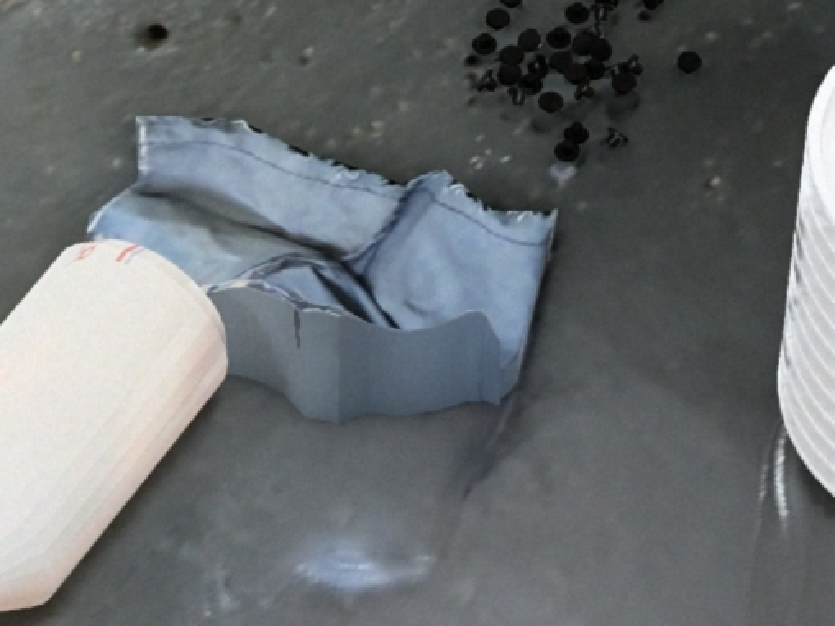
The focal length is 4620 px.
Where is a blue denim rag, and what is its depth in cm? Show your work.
Position in the image: (394, 272)
Endpoints: (88, 221), (527, 331)
Apparent size = √((527 − 88)² + (331 − 221)²) = 453 px
Actual size ≈ 19.7 cm
Distance = focal length × actual size / apparent size = 4620 × 19.7 / 453 = 200.9 cm
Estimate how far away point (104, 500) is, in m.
1.89
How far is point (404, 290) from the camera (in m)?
2.00
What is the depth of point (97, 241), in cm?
194.0
